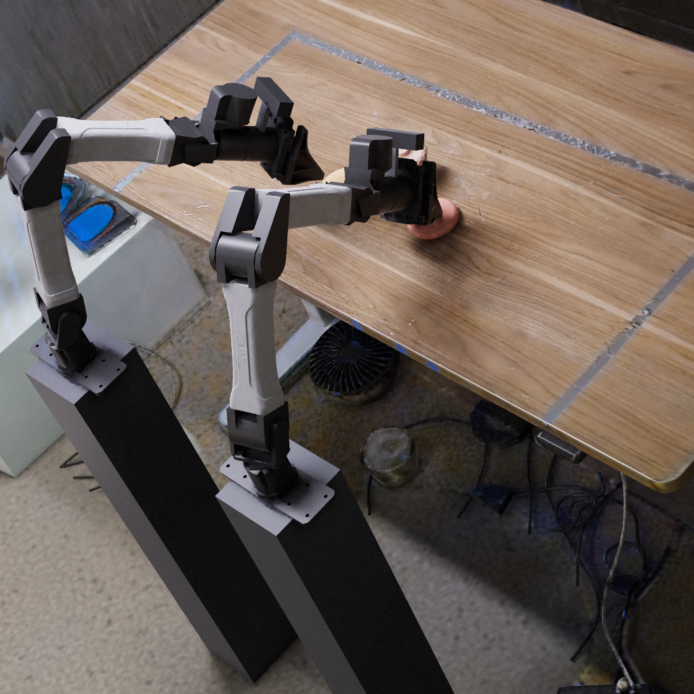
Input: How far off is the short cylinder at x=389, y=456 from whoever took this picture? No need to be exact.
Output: 13 feet
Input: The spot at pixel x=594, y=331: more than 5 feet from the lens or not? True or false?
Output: true
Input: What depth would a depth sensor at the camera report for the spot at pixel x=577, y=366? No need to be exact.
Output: 9 feet
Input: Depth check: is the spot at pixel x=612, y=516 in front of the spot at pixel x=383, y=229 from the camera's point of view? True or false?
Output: false
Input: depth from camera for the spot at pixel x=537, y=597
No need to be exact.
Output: 12 feet
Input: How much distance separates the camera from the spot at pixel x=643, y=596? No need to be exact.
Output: 12 feet
